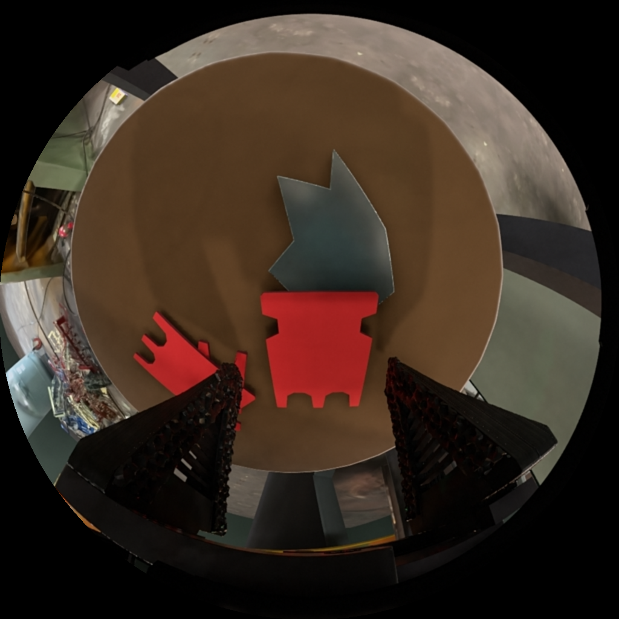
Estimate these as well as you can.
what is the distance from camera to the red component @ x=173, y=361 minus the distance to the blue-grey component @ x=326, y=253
22 mm.
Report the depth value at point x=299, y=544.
230 mm.
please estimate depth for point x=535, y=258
96 mm.
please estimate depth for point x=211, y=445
70 mm.
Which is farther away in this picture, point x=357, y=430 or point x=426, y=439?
Point x=357, y=430.
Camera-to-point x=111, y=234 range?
80 mm.
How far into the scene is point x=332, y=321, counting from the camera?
94 mm.
